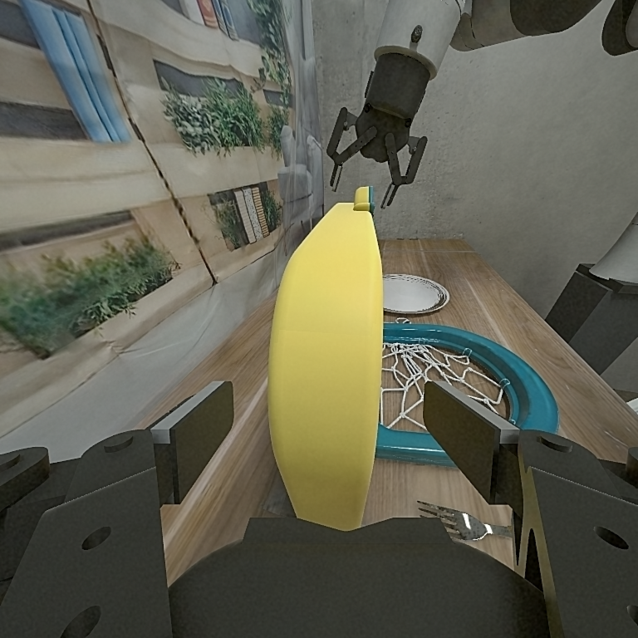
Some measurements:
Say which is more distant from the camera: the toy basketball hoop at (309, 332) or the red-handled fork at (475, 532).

The red-handled fork.

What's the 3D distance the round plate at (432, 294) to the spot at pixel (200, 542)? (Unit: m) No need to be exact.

About 0.69m.

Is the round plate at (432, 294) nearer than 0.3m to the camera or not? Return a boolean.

False

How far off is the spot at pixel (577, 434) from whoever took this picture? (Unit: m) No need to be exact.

About 0.29m.

